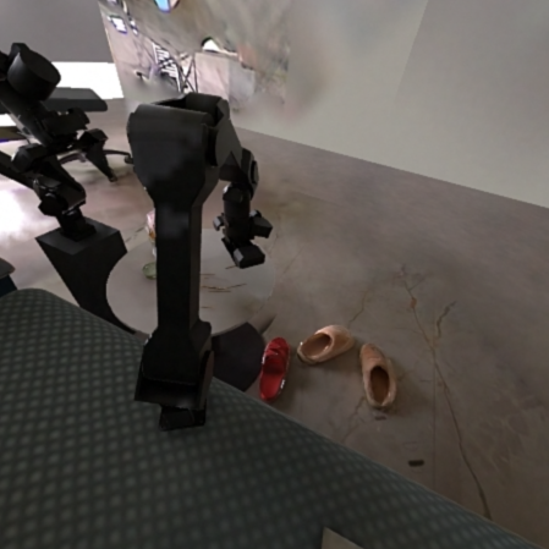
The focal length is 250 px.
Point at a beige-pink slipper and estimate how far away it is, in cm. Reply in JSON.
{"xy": [333, 336], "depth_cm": 96.9}
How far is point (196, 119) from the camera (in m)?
0.222
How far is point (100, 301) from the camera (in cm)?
77.1
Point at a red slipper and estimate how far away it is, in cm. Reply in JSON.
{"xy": [268, 379], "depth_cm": 87.4}
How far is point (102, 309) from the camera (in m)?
0.796
